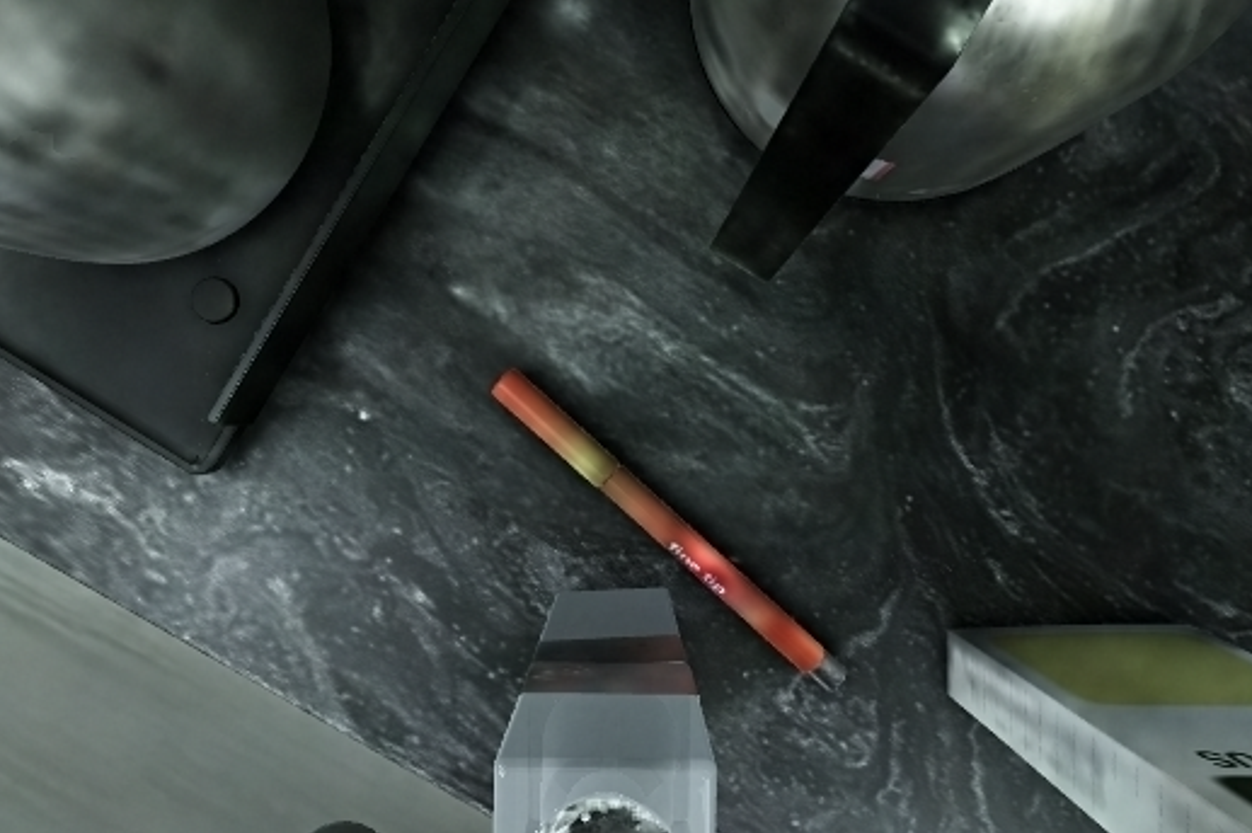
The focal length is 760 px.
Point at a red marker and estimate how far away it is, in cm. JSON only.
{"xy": [734, 589], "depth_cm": 29.0}
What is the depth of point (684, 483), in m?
0.30
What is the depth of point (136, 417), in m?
0.29
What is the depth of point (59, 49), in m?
0.18
